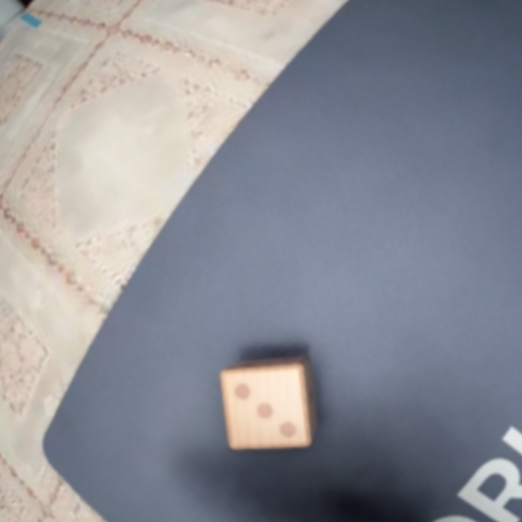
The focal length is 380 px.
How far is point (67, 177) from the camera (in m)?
0.183
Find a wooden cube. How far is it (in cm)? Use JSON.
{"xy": [277, 392], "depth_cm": 12.5}
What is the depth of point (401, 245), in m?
0.147
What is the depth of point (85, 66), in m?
0.186
